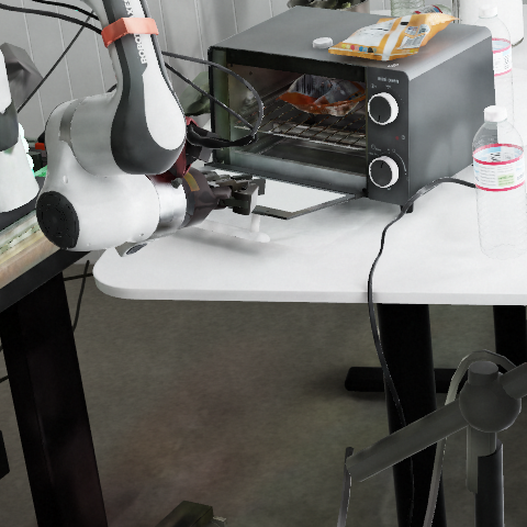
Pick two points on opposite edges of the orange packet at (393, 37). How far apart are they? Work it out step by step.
True size ≈ 14.8 cm
Opposite edges: (331, 46), (438, 32)
Size in pixels = √((438 − 331)² + (46 − 32)²) = 108 px
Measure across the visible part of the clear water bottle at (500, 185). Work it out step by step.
True size ≈ 18.0 cm
Opposite edges: (496, 122), (505, 260)
Size in pixels = √((505 − 496)² + (260 − 122)²) = 138 px
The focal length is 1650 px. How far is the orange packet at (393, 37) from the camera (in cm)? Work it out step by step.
Distance from the camera = focal length × true size / size in pixels = 1650 × 14.8 / 108 = 226.1 cm
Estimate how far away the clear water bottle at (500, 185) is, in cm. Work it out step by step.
Distance from the camera = focal length × true size / size in pixels = 1650 × 18.0 / 138 = 215.2 cm
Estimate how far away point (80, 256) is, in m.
2.454
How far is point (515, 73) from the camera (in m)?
2.720
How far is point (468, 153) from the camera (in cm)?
232.6
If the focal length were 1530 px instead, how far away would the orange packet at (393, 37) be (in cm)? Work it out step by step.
Distance from the camera = focal length × true size / size in pixels = 1530 × 14.8 / 108 = 209.7 cm
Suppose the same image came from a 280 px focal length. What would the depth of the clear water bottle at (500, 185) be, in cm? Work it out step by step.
Distance from the camera = focal length × true size / size in pixels = 280 × 18.0 / 138 = 36.5 cm
